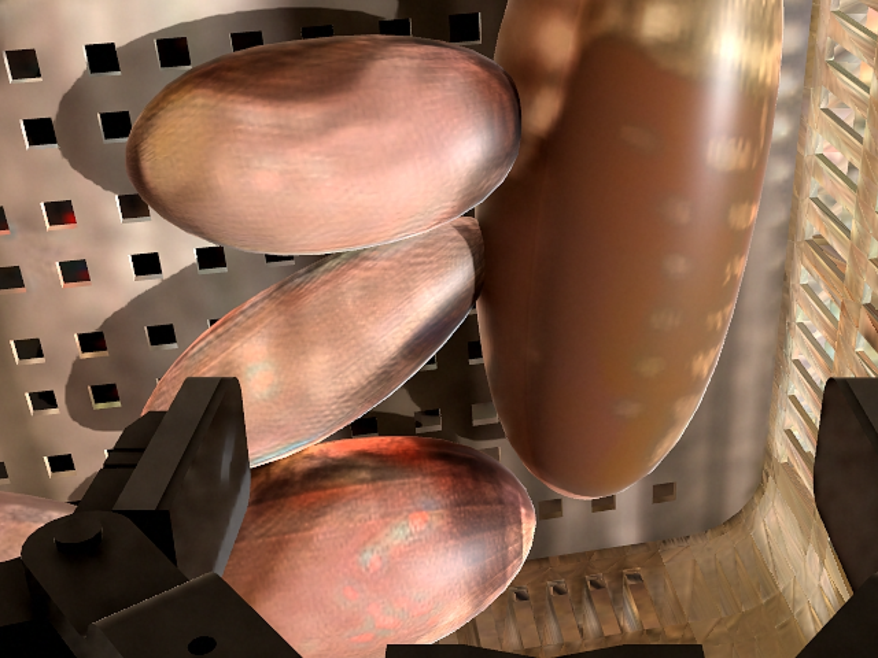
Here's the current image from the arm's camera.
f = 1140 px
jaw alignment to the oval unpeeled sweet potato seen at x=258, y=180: 6.3 centimeters to the left and 0.3 centimeters up.
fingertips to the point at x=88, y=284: 20.0 centimeters.
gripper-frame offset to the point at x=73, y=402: 13.6 centimeters to the left, 8.0 centimeters down and 15.2 centimeters forward.
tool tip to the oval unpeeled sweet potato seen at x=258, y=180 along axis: 11.0 centimeters.
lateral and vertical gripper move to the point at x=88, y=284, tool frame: 12.5 centimeters to the left and 4.1 centimeters down.
